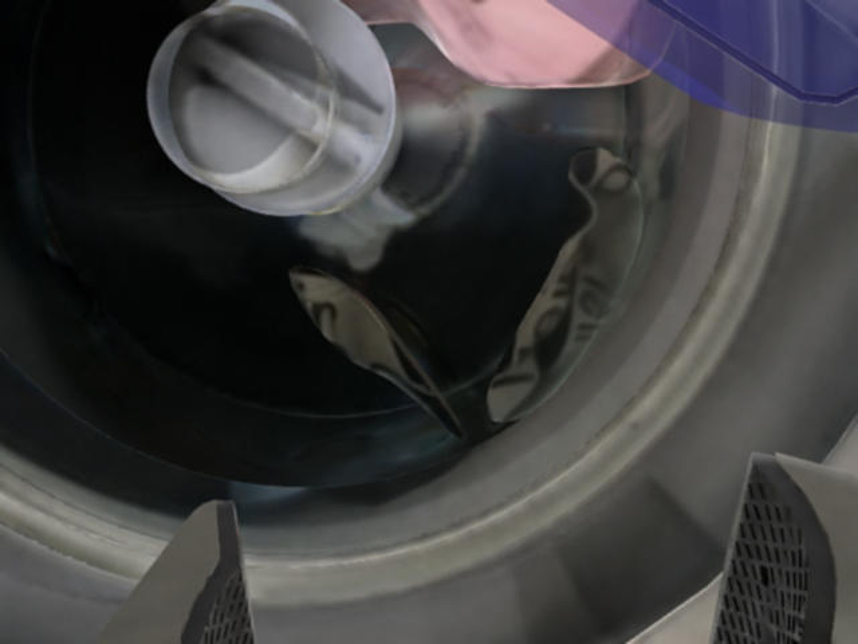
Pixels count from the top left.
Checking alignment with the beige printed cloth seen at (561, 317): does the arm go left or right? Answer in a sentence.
Compared with the jaws, the beige printed cloth seen at (561, 317) is off to the right.
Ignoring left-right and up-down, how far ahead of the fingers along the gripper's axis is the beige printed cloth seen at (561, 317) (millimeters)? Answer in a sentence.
The forward distance from the fingertips along the gripper's axis to the beige printed cloth seen at (561, 317) is 299 millimeters.
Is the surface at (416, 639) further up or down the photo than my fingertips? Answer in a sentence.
The surface at (416, 639) is further down in the photo.
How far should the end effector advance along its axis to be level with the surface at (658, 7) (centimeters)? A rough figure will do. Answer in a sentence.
Only counting the approach direction, the surface at (658, 7) is forward of the fingertip plane by 11 centimeters.
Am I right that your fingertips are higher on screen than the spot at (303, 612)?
Yes.
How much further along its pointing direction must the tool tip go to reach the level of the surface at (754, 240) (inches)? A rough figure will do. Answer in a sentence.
The gripper's remaining advance to be level with the surface at (754, 240) is 8 inches.
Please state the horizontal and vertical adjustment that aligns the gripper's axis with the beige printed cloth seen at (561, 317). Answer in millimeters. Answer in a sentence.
The in-plane displacement from the gripper axis to the beige printed cloth seen at (561, 317) amounts to 46 millimeters to the right and 143 millimeters down.
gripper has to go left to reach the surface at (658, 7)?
no
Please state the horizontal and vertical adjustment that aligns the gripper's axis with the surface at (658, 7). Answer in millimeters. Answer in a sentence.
Aligning the claw with the surface at (658, 7) in the gripper's own frame takes 38 millimeters to the right and 53 millimeters up.
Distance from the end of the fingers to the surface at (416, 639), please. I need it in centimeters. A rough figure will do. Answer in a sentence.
From the end effector fingertips to the surface at (416, 639) it is 21 centimeters.
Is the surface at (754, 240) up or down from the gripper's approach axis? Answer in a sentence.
To aim directly at the surface at (754, 240), the end effector must shift, in its own frame, down.
